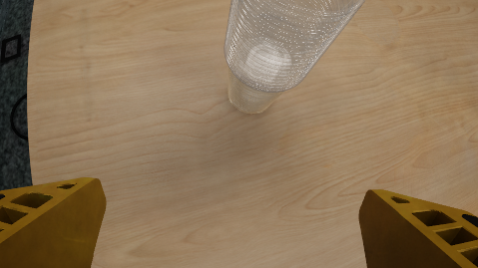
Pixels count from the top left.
what's the side-to-side gap from the fingers to point (313, 129)
Roughly is fine.
=> 8cm to the right
Is the clear plastic cup at (237, 94) less than 12cm away from the gripper tips or not? Reply YES or NO.
=> NO
Would a 10cm advance of the TCP along its approach vector fall short of point (350, 107)? Reply YES or NO.
=> YES
How deep is point (313, 129) relative to the fingertips, in the gripper's pointing direction? Roughly is fine.
=> 19cm
By how much, and which way, is point (350, 107) off to the side of the gripper? Roughly is fine.
=> 13cm to the right
